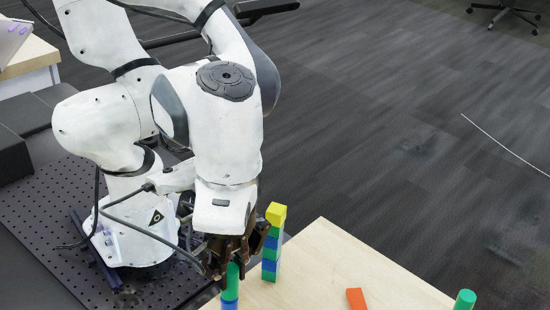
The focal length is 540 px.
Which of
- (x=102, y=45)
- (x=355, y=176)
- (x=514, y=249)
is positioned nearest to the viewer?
(x=102, y=45)

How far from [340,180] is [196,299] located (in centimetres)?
167.8

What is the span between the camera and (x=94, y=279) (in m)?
1.152

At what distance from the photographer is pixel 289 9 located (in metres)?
1.392

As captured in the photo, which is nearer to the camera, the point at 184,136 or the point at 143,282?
the point at 184,136

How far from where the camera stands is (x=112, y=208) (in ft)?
3.559

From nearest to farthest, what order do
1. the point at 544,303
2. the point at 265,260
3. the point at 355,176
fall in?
the point at 265,260
the point at 544,303
the point at 355,176

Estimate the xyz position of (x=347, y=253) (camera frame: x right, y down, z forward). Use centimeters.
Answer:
(15.3, 20.6, 112.0)

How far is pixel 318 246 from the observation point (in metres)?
1.131

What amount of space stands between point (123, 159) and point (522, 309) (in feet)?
5.940

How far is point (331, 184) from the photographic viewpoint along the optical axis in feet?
8.847

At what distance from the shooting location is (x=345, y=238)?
1154mm

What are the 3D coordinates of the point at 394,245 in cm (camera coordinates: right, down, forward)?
(53.4, 40.3, 237.1)

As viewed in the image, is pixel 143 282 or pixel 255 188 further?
pixel 143 282

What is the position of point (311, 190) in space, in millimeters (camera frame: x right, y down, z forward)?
(179, 174, 2653)

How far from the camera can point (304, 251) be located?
3.672ft

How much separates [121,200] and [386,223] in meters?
1.923

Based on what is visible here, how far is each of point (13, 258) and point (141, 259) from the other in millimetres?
313

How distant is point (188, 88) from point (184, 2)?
0.633 ft

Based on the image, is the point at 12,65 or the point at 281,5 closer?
the point at 281,5

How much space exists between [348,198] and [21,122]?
152.6 cm

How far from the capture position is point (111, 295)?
3.672 ft

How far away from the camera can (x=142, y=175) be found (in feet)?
3.313
